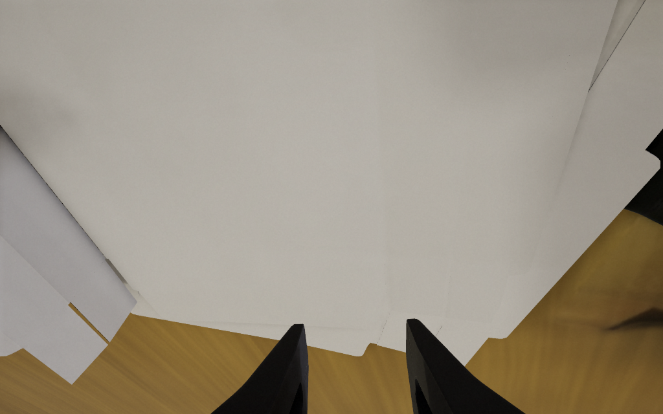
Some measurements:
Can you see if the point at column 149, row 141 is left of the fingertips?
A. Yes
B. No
A. Yes
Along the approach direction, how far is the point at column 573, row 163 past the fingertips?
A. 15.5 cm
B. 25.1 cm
B. 25.1 cm
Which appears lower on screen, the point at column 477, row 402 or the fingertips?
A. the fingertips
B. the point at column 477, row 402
B. the point at column 477, row 402
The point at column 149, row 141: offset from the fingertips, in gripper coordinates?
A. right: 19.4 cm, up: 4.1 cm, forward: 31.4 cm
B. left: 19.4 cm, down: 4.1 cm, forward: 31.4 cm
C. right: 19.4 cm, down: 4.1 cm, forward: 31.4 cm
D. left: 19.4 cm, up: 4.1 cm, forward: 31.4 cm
B. left: 19.4 cm, down: 4.1 cm, forward: 31.4 cm
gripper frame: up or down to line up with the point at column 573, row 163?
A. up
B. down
B. down
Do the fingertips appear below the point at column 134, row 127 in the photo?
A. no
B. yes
B. yes
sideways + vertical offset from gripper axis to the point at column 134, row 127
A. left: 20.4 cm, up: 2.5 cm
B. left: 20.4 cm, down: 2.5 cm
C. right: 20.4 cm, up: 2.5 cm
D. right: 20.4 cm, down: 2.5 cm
B. left: 20.4 cm, down: 2.5 cm
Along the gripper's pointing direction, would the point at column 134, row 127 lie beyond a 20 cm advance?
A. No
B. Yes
B. Yes
